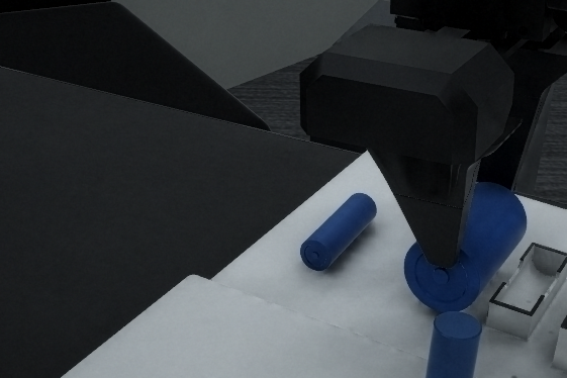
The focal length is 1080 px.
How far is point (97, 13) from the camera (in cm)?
148.8
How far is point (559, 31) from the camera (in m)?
0.453
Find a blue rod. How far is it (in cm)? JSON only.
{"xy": [358, 217], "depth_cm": 48.1}
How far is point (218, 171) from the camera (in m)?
0.546
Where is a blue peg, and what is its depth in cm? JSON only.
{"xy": [464, 333], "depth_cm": 34.9}
